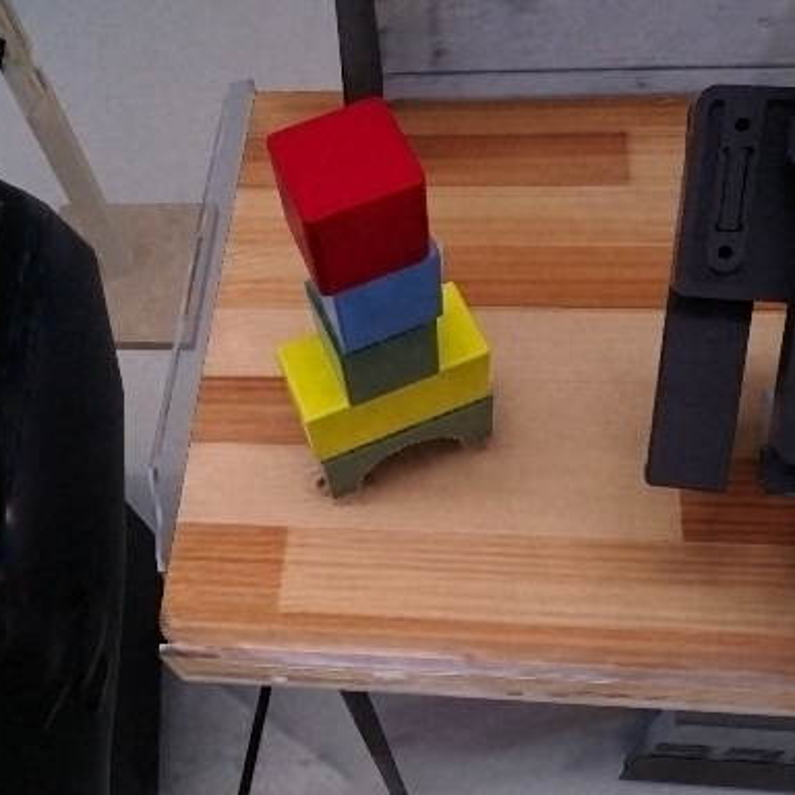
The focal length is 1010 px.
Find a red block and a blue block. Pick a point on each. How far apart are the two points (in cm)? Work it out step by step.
Red block: at (361, 181), depth ≈ 22.5 cm
Blue block: at (359, 315), depth ≈ 25.9 cm
Gap in the image plane ≈ 2.7 cm
Depth gap = 25.9 - 22.5 = 3.4 cm
Total distance = √(gap in the image plane² + depth gap²) = √(2.7² + 3.4²) = 4.3 cm
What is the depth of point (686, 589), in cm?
32.2
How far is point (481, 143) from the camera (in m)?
0.421
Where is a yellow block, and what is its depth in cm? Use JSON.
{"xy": [361, 425], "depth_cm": 31.1}
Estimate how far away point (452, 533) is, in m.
0.339
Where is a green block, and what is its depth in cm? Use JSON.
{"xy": [367, 384], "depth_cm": 28.9}
